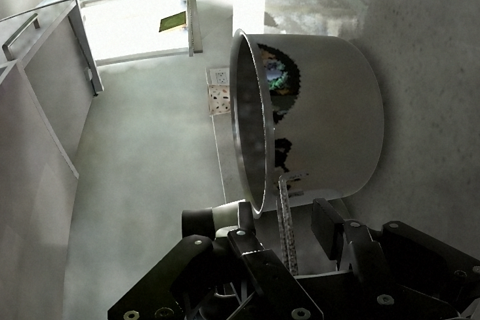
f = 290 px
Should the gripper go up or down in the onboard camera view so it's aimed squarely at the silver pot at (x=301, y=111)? up
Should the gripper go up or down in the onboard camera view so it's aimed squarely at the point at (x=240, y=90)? up
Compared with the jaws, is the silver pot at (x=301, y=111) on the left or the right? right
